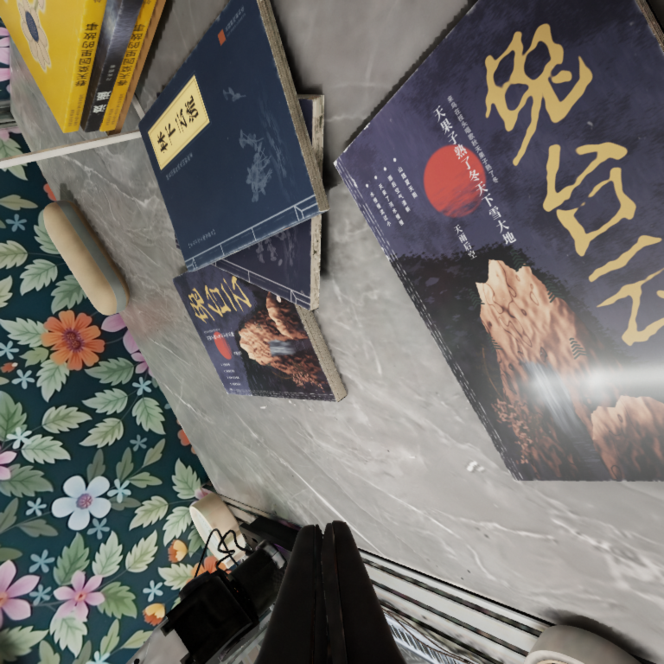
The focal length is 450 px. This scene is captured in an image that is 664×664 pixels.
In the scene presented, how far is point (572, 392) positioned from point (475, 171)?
11.0 centimetres

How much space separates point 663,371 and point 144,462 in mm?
838

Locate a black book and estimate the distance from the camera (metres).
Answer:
[111, 38], 0.269 metres

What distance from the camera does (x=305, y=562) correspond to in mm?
81

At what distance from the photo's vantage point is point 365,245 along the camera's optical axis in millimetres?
283

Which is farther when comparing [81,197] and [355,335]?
[81,197]

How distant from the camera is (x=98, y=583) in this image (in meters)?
0.764

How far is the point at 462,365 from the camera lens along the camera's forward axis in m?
0.251

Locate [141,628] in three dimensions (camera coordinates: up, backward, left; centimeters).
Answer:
(-51.6, -78.7, 33.1)

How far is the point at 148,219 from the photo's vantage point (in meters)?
0.505

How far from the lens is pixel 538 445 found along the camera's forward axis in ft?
0.779

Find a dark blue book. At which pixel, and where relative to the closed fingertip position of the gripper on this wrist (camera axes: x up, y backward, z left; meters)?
(249,106), offset (0.183, -0.177, 0.048)

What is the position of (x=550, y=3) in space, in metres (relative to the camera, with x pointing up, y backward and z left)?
(0.111, -0.153, -0.074)

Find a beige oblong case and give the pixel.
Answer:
(60, 222)

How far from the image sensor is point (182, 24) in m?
0.316

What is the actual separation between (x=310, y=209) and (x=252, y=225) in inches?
2.45

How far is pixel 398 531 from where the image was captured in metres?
0.409

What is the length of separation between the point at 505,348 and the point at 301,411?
0.839 ft

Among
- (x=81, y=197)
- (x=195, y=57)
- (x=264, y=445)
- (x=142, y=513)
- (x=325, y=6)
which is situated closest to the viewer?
(x=325, y=6)

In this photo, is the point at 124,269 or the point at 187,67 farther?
the point at 124,269
